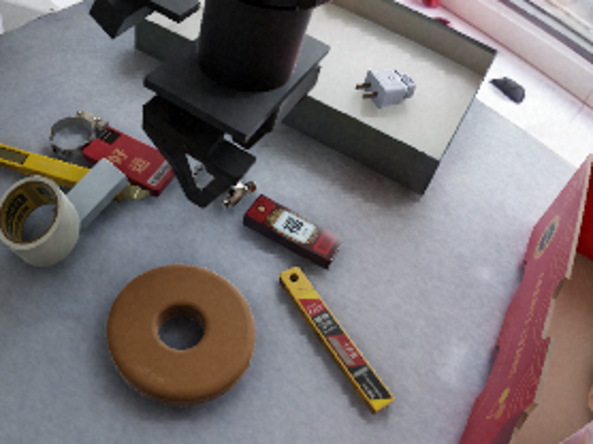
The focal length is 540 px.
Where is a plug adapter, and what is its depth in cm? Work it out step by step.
Pixel: (391, 92)
Endpoints: (365, 90), (415, 85)
Size in pixels = sqrt((415 - 365)**2 + (90 - 85)**2) = 50 px
Physical size ~ 4.7 cm
Distance from the camera = focal length * physical size / size in pixels = 540 * 4.7 / 50 = 50.8 cm
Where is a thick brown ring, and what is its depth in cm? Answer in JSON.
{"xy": [163, 363], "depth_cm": 26.3}
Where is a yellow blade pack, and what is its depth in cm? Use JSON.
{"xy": [359, 366], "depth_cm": 30.6}
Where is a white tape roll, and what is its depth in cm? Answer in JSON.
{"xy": [41, 255], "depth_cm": 27.6}
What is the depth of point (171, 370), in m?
0.262
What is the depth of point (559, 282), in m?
0.287
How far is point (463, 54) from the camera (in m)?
0.559
